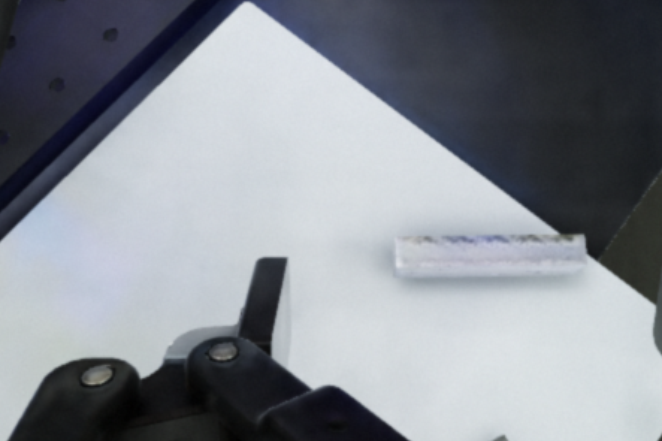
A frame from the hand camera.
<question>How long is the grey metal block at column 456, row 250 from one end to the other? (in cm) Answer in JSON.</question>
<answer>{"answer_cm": 6.0}</answer>
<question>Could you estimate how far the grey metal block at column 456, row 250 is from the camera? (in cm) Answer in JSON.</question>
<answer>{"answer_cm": 21.8}</answer>
